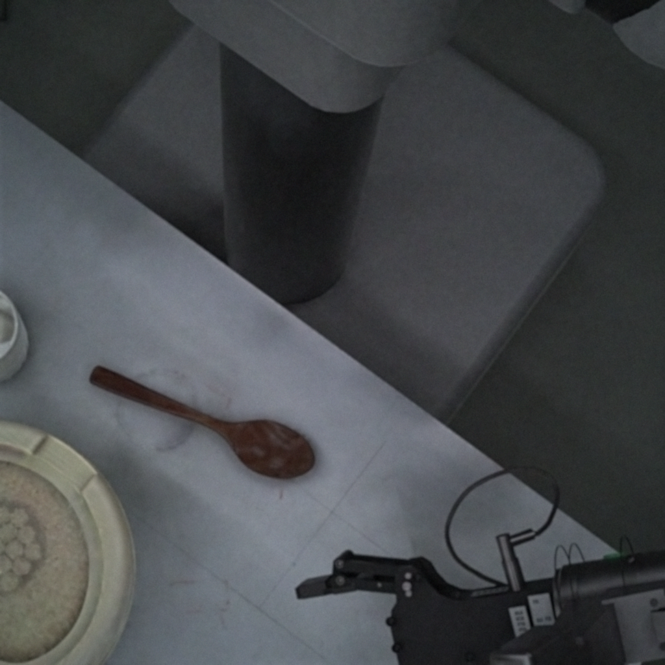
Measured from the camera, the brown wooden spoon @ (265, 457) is 1.26 m away.
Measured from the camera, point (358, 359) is 1.70 m away.
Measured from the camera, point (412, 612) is 0.94 m away.
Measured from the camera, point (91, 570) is 1.09 m away.
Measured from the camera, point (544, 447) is 1.96 m away.
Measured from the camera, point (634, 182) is 2.06 m away.
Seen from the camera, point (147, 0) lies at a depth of 2.08 m.
